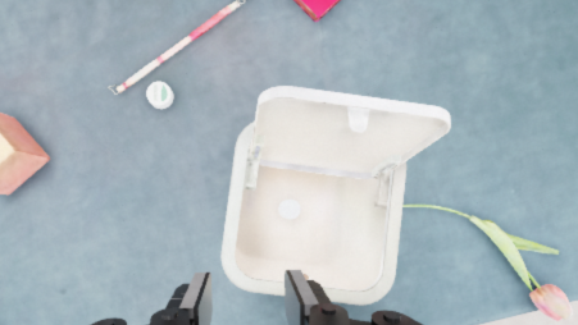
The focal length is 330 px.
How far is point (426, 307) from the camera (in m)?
0.42
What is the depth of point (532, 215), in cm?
42.9
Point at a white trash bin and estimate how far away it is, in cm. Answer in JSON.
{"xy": [369, 136], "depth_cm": 22.1}
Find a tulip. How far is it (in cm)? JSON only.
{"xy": [550, 306], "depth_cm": 39.6}
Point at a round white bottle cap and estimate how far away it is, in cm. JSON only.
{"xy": [164, 94], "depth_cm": 40.6}
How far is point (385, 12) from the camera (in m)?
0.43
